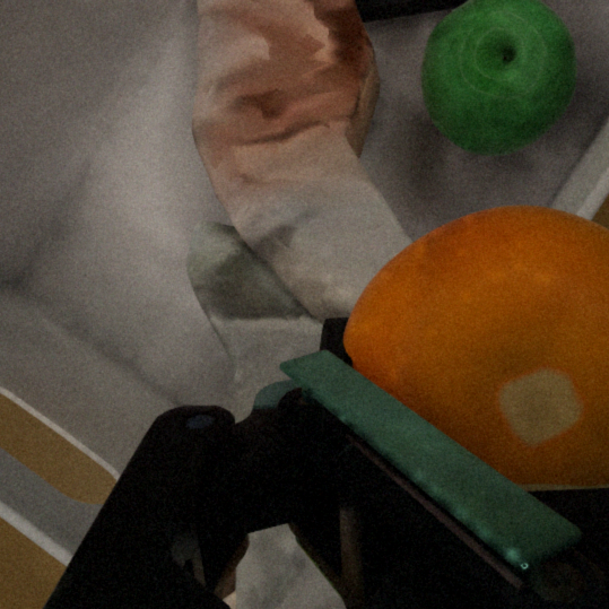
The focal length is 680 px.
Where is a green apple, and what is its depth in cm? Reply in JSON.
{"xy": [487, 68], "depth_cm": 31.5}
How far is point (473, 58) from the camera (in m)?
0.313
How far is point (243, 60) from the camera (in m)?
0.350
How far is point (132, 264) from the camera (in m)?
0.414
